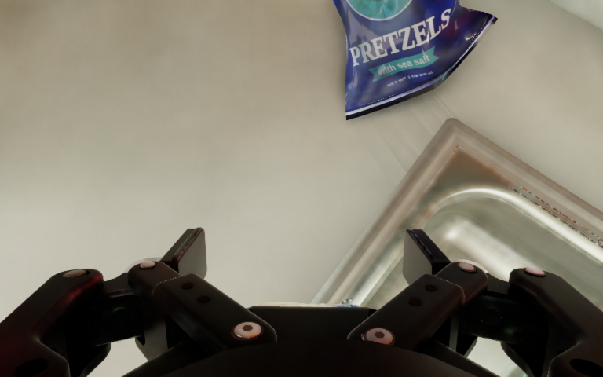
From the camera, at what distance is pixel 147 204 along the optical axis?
367mm

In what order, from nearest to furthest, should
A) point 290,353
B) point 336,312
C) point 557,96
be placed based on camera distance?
point 290,353 → point 336,312 → point 557,96

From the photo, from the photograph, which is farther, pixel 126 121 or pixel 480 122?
pixel 126 121

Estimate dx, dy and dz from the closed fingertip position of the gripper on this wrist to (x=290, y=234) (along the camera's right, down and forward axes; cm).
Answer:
(-1.1, 1.6, 15.9)

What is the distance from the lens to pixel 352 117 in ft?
1.110

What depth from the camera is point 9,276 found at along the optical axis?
38.5cm

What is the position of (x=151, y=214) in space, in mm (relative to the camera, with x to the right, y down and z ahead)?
(-140, 24, 365)

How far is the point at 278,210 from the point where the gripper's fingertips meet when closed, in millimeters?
164

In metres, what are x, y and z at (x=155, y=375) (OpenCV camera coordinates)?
(-0.029, 0.037, 0.078)

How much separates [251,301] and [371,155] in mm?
164

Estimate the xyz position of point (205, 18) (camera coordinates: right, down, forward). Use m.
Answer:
(-0.092, -0.162, 0.373)

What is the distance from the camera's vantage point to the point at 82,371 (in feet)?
0.358

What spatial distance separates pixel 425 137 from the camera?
1.079 feet

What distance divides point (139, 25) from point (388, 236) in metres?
0.311

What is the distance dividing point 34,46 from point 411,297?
1.520 ft

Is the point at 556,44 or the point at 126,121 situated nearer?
the point at 556,44

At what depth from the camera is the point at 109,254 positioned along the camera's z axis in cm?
36.9

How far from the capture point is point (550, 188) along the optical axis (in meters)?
0.307

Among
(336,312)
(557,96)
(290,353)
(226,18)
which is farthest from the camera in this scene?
(226,18)

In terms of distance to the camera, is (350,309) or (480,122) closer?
(350,309)

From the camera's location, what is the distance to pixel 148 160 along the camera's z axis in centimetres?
37.0

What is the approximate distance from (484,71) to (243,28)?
0.712 ft

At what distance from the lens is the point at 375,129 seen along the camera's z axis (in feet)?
1.104

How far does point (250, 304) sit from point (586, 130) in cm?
30.7

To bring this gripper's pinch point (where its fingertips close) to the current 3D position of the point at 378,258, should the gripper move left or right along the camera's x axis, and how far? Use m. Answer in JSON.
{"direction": "right", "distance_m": 0.063}

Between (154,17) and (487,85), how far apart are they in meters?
0.313

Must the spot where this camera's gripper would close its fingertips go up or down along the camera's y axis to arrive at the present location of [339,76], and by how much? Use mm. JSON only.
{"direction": "up", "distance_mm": 123}
